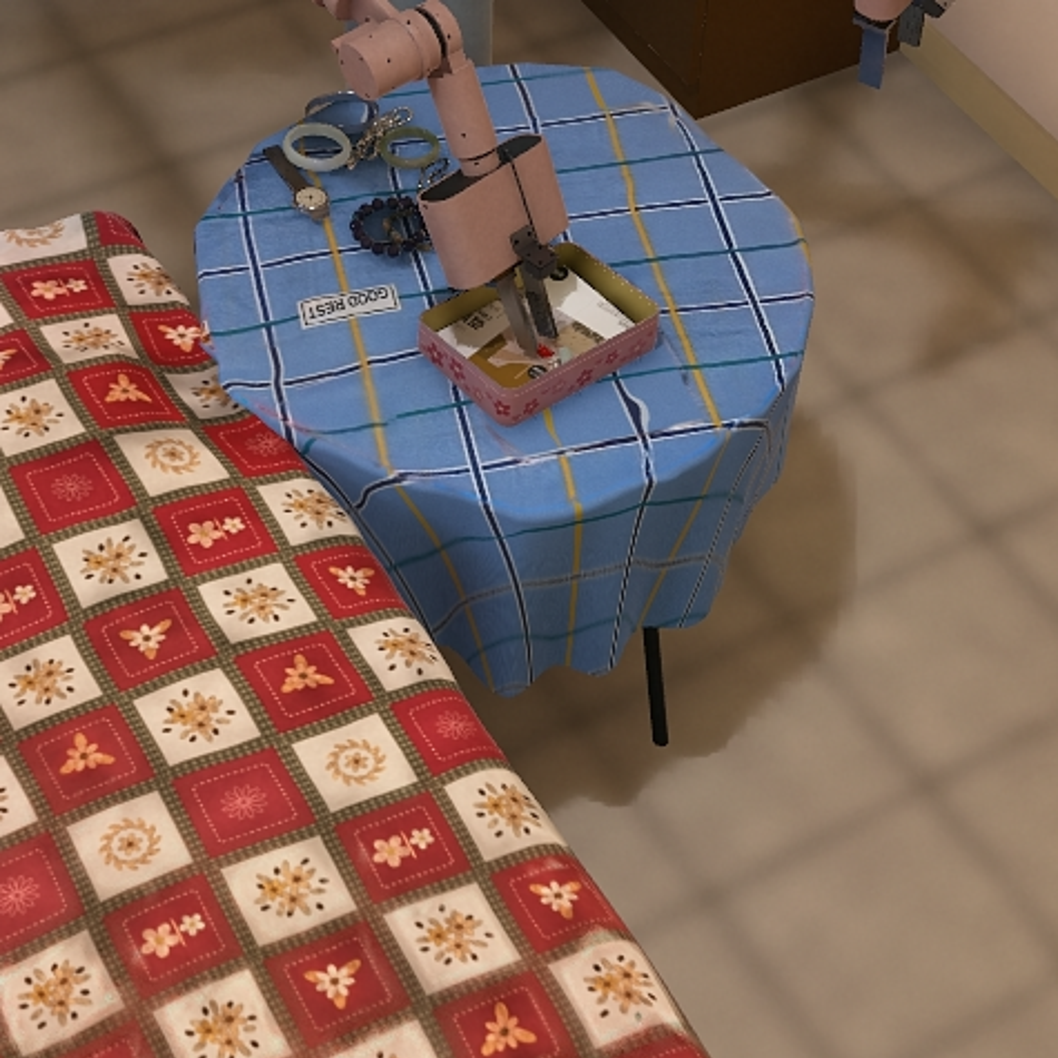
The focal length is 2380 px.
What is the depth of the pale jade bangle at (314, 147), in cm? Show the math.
Actual size ≈ 7.2 cm
Edges: (283, 147), (351, 147)
Size in the image = 351 - 283 = 68 px
Distance = focal length · actual size / size in the image = 2380 · 7.2 / 68 = 252.0 cm
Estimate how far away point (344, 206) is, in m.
2.531
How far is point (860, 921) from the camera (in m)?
2.710
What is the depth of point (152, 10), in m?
3.688
